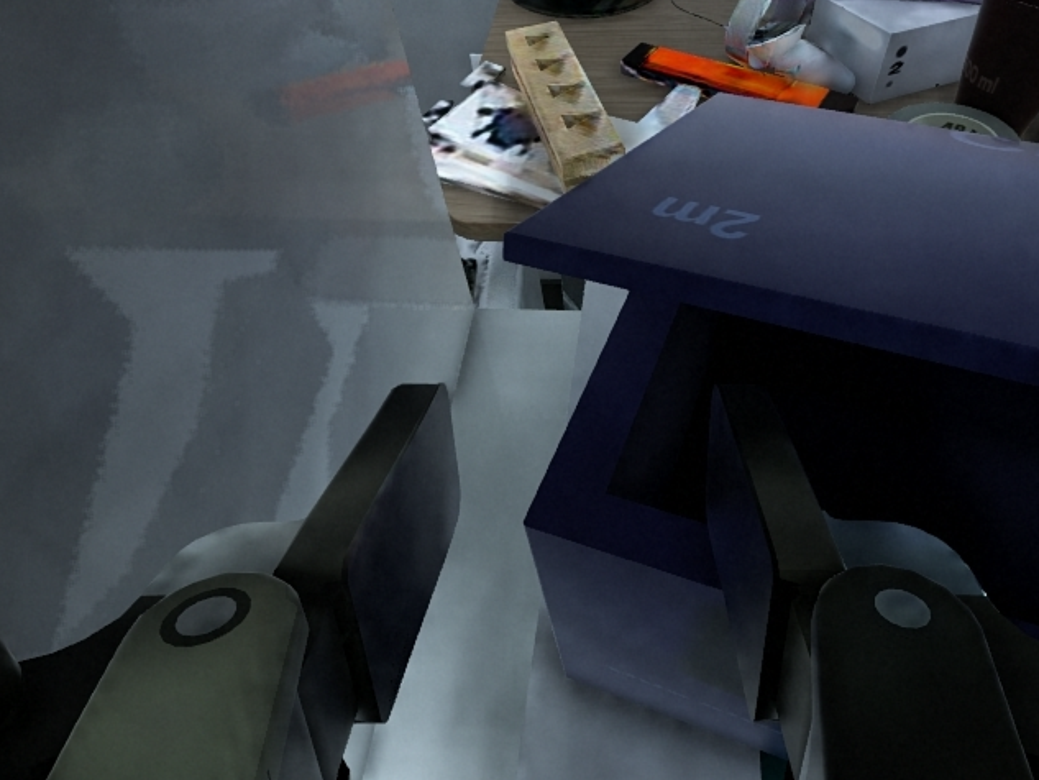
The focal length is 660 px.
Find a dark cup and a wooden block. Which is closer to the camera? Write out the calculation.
Dark cup: pixel (1028, 35), depth: about 48.6 cm
Wooden block: pixel (558, 107), depth: about 56.6 cm
Comparison: 48.6 < 56.6
Closer: dark cup
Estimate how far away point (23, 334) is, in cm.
10.4
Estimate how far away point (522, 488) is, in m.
0.310
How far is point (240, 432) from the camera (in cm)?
16.1
